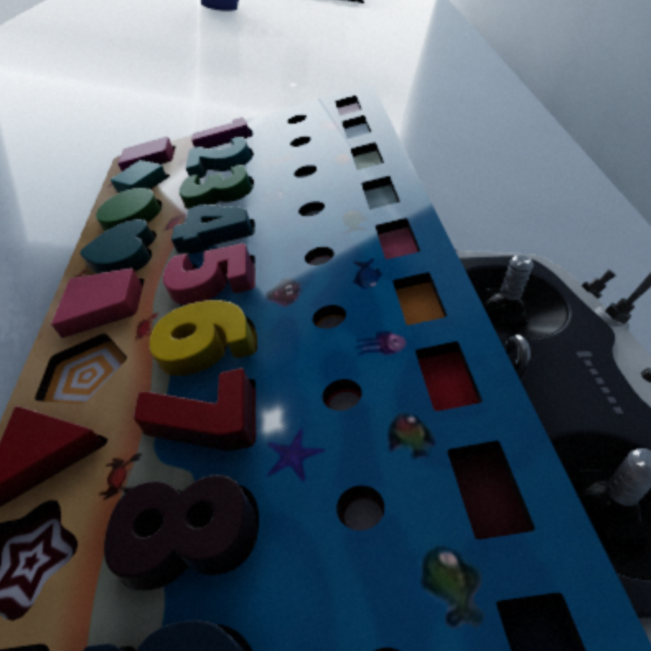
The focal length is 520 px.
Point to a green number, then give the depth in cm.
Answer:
(208, 188), 26.4 cm

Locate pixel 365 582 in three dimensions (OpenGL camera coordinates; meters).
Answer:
(0.008, -0.059, -0.118)

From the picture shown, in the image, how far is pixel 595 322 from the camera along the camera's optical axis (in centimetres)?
20.5

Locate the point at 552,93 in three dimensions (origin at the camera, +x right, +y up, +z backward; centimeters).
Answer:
(28.4, 29.5, -70.1)

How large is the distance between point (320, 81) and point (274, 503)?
527 mm

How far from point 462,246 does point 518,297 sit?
0.506 feet

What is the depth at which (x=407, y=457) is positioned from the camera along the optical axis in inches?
5.51

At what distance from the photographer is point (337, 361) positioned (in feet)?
0.56

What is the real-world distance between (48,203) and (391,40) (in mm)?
606

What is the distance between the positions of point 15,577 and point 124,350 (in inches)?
3.33

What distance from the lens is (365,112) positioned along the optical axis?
1.007 feet

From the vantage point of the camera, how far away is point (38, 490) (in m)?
0.15

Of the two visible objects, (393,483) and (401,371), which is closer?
(393,483)

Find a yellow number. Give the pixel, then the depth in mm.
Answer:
(221,325), 183 mm

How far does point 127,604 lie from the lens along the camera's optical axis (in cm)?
12.4

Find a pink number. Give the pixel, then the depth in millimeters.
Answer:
(208, 282), 206 millimeters

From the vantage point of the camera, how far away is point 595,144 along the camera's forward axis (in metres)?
0.59

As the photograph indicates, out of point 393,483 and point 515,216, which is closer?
point 393,483

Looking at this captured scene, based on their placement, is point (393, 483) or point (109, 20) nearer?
point (393, 483)

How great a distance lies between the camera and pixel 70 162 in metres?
0.35
